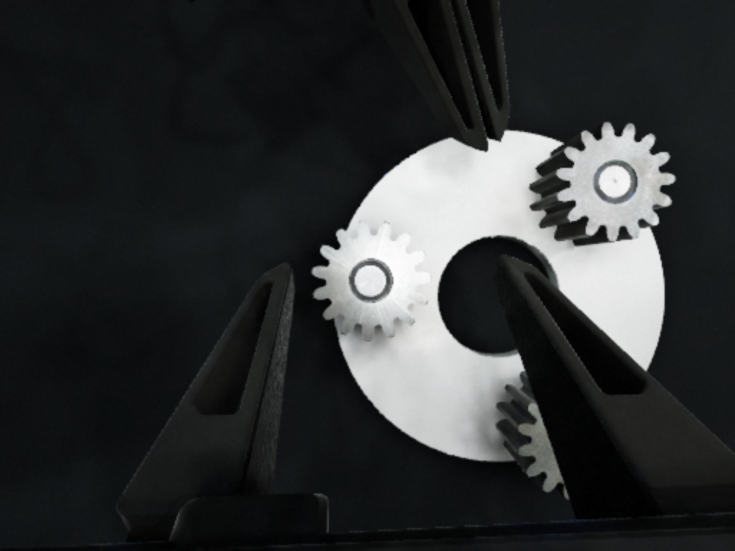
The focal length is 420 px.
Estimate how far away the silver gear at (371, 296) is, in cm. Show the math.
True size ≈ 3.7 cm
Endpoints: (371, 235), (371, 340)
Size in the image = 340 - 235 = 105 px
Distance = focal length · true size / size in the image = 420 · 3.7 / 105 = 14.8 cm
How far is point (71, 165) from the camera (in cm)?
18.1
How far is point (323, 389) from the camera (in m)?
0.182
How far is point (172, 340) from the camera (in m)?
0.181
